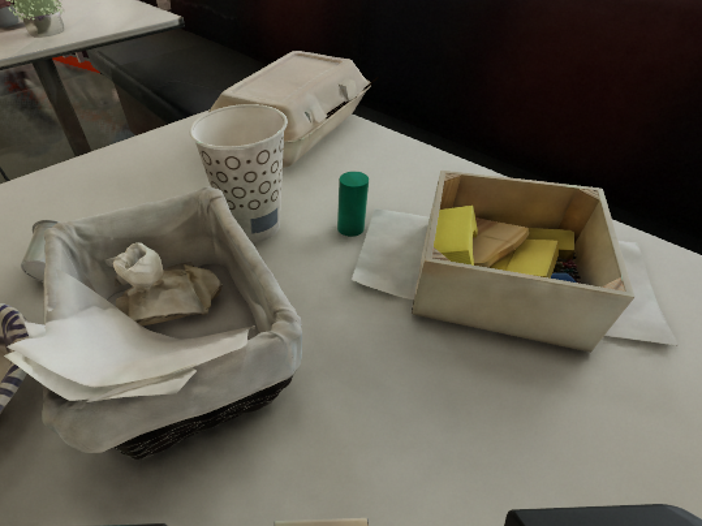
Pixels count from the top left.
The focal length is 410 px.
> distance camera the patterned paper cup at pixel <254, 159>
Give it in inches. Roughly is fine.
14 in.
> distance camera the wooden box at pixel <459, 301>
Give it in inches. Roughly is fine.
13 in.
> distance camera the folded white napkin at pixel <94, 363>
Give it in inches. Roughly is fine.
8 in.
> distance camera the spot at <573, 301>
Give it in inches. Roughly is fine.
12 in.
